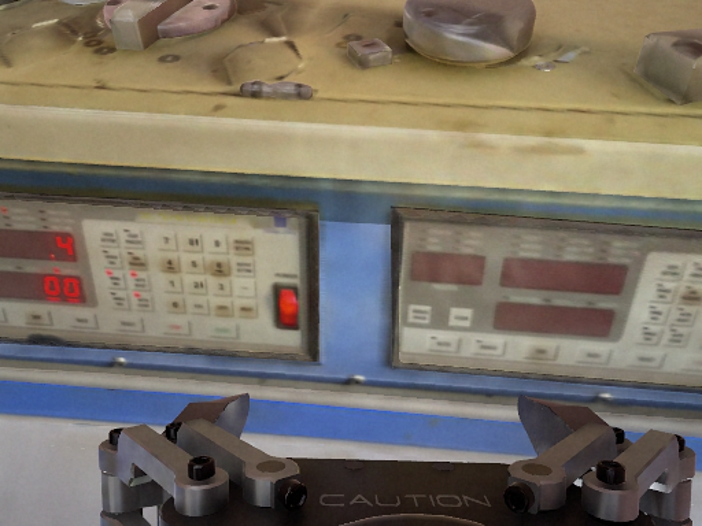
Depth-wise, the machine control panel @ (x=627, y=332) or pixel (x=527, y=491): which comes first?
pixel (x=527, y=491)
What's the depth of the metal block @ (x=379, y=51) in this frame?
327 mm
Which sits further from the lens, pixel (x=691, y=48) or pixel (x=184, y=484)?
pixel (x=691, y=48)
Checking: how far is pixel (x=529, y=11) from my camera right now?
327 mm
Which is nearer to us in this shot, pixel (x=602, y=348) or pixel (x=98, y=512)?
pixel (x=98, y=512)
